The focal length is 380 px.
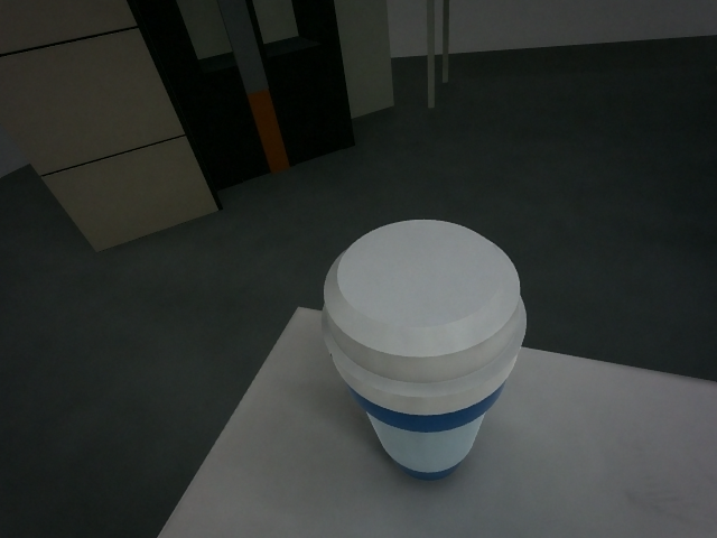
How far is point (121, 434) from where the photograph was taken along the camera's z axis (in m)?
1.110

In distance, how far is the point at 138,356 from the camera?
1330 millimetres

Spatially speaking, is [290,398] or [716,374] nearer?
[290,398]

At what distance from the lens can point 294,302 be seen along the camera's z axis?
143.2 cm

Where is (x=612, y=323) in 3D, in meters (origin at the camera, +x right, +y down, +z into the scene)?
(0.782, 0.167, 1.168)

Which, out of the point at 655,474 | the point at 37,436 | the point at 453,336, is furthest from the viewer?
the point at 37,436

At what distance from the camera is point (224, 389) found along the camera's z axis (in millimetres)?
1179

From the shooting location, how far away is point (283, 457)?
22.2 centimetres

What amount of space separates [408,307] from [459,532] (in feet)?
0.450

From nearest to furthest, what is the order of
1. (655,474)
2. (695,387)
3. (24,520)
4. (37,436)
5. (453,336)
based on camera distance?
(453,336)
(655,474)
(695,387)
(24,520)
(37,436)

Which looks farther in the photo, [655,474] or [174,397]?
[174,397]

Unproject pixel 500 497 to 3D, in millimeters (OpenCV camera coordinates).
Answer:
(72, 115, 192)

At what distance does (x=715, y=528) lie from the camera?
0.560ft

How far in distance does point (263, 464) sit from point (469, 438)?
12.4 cm

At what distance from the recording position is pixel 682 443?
0.651ft

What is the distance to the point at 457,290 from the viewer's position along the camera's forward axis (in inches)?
4.68

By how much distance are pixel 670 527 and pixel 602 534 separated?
31 mm

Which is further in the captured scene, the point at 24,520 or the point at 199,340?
the point at 199,340

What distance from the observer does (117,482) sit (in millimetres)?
1004

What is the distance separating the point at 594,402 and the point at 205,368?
1.240 m

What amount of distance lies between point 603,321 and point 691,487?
116.3cm

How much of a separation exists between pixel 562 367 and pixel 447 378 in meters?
0.165

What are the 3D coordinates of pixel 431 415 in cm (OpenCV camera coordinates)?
(2.5, 5.0, 12.9)
